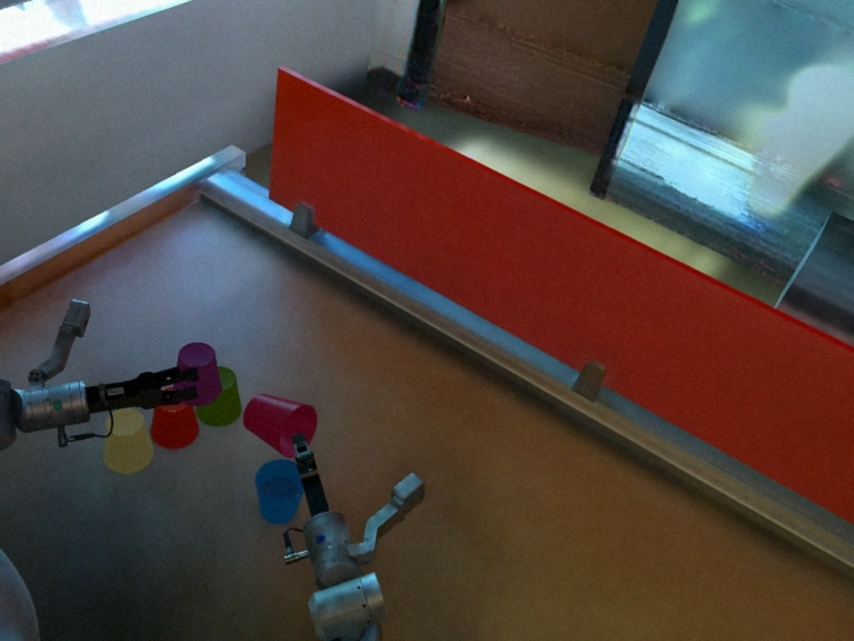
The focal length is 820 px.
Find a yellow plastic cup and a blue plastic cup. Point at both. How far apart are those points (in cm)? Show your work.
Yellow plastic cup: at (131, 444), depth ≈ 126.8 cm
Blue plastic cup: at (276, 481), depth ≈ 128.9 cm
Gap across the image ≈ 22.8 cm
Depth gap = 128.9 - 126.8 = 2.1 cm
Straight-line distance = √(gap across the image² + depth gap²) = √(22.8² + 2.1²) = 22.9 cm
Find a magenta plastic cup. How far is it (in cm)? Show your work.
Pixel: (276, 432)
Opposite edges: (243, 417), (314, 435)
Apparent span = √((314 - 243)² + (435 - 417)²) = 73 px
Actual span ≈ 10.2 cm
Distance from the camera = focal length · actual span / apparent span = 820 · 10.2 / 73 = 114.6 cm
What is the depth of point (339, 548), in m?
1.022
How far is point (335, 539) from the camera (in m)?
1.029
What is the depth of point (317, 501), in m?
1.074
